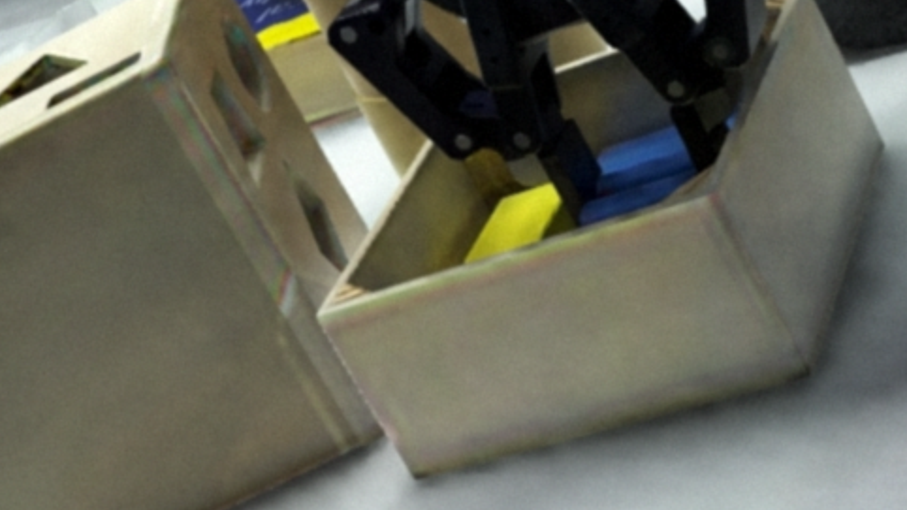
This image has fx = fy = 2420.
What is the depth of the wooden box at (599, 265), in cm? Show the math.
Actual size ~ 18.3 cm
Edges: (350, 373), (884, 144)
Apparent size = sqrt((884 - 350)**2 + (373 - 144)**2) = 581 px
Distance from the camera = focal length * actual size / apparent size = 2420 * 18.3 / 581 = 76.2 cm
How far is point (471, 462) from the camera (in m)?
0.715
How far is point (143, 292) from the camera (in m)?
0.745
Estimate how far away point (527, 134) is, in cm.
72.8
